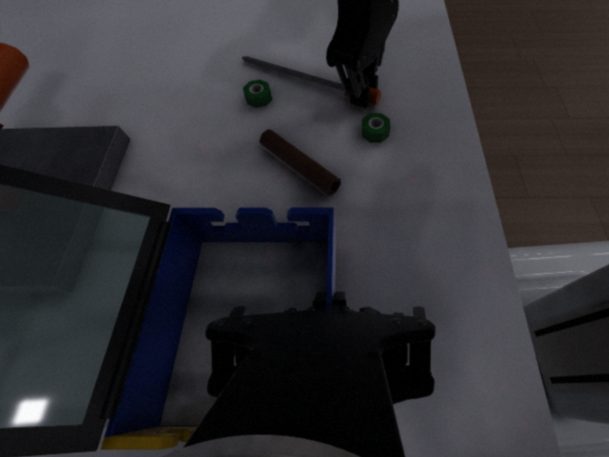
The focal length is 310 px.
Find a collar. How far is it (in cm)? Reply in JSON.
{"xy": [375, 131], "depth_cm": 28.1}
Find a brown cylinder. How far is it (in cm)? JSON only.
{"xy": [328, 180], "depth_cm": 25.1}
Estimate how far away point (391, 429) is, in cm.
6.2
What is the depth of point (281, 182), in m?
0.272
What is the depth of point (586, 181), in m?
1.165
